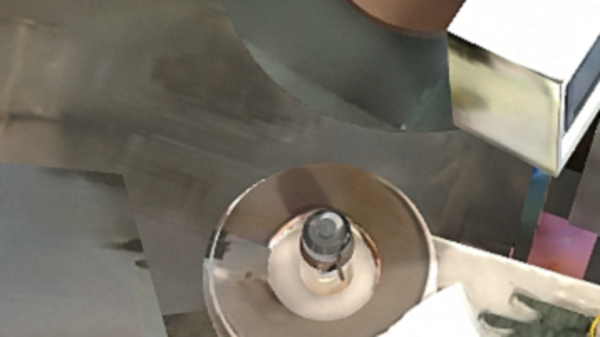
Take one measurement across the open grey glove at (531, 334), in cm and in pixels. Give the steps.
Actual span ≈ 17.3 cm
Opposite edges: (492, 333), (594, 336)
Apparent span = √((594 - 492)² + (336 - 333)²) = 102 px
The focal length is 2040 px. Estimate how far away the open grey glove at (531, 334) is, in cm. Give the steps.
Depth = focal length × actual span / apparent span = 2040 × 17.3 / 102 = 346.0 cm
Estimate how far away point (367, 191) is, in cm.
362.1
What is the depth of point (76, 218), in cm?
375.2
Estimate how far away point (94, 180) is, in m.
3.776
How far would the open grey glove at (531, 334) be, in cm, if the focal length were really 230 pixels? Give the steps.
Depth = focal length × actual span / apparent span = 230 × 17.3 / 102 = 39.0 cm
